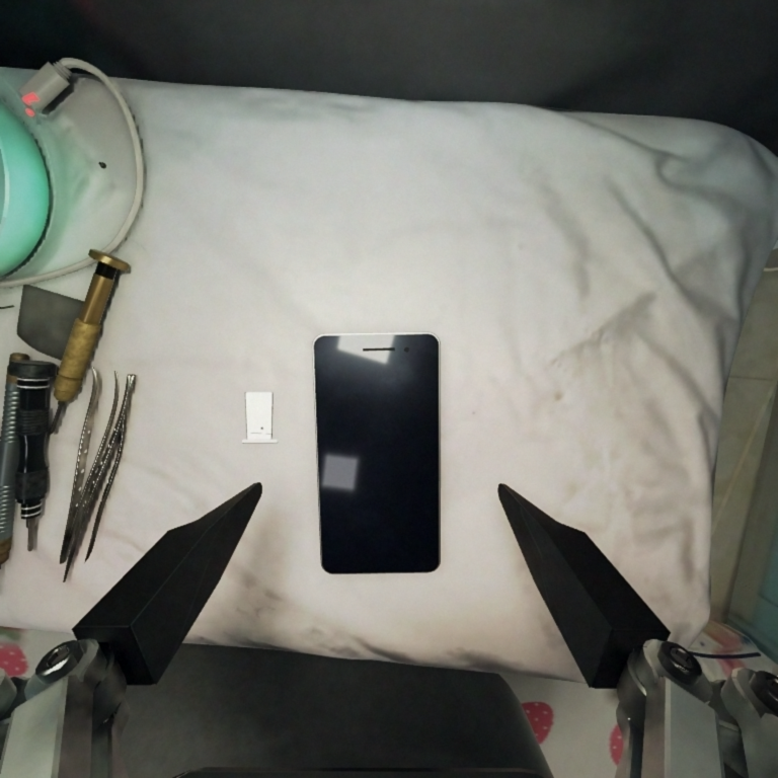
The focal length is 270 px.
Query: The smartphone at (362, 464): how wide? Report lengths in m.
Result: That'd be about 0.076 m.
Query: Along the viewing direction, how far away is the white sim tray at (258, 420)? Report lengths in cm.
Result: It's roughly 16.9 cm from the lens.
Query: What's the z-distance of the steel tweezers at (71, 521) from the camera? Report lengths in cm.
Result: About 17.1 cm from the camera.
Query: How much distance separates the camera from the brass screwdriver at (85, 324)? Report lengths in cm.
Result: Estimated at 15.5 cm.
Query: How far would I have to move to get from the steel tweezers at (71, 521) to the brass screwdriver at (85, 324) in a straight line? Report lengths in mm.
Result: Somewhere around 126 mm.
